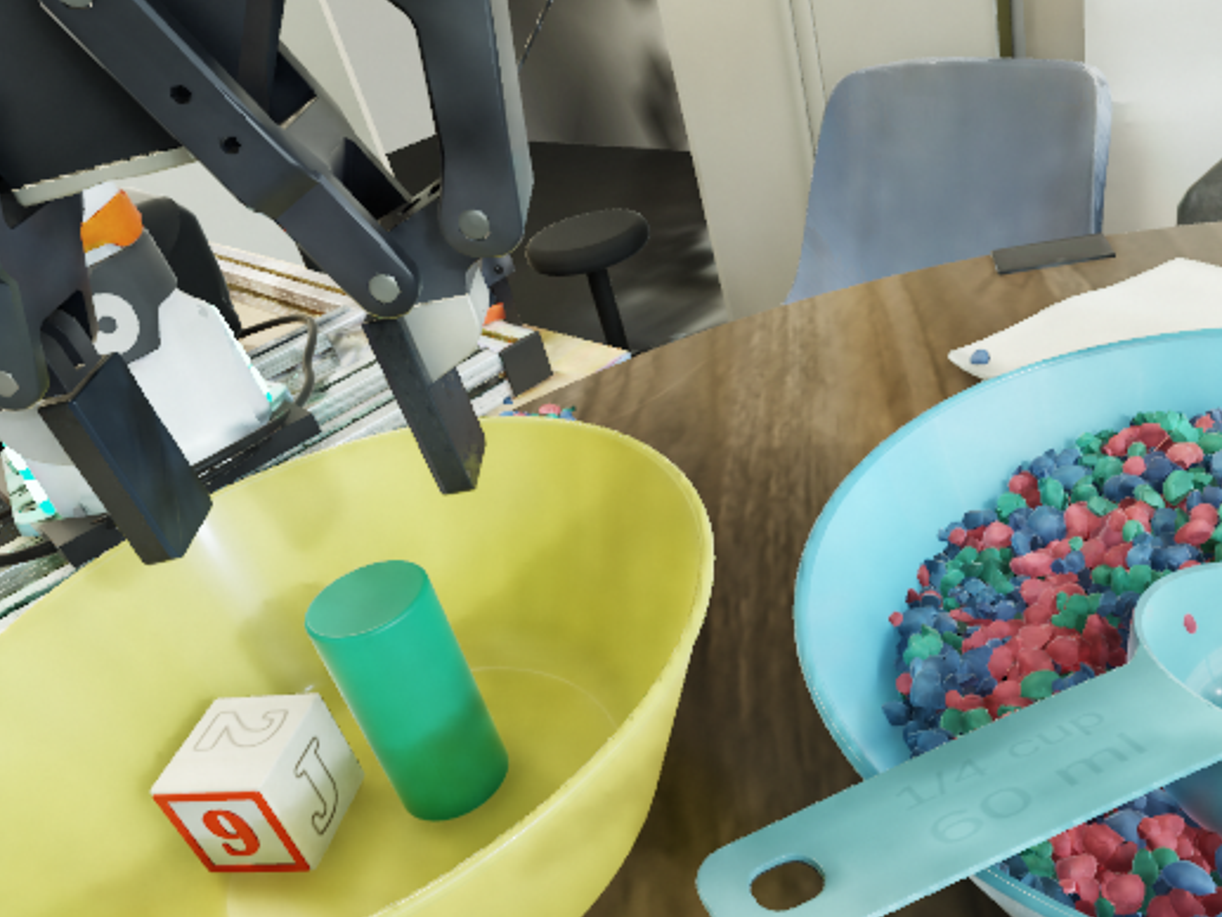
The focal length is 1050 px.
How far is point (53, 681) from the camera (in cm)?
25.4
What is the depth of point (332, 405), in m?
0.771
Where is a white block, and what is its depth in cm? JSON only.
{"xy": [239, 764], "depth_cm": 24.2}
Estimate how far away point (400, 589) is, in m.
0.234
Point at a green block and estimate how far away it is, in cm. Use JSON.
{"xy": [407, 698], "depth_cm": 23.4}
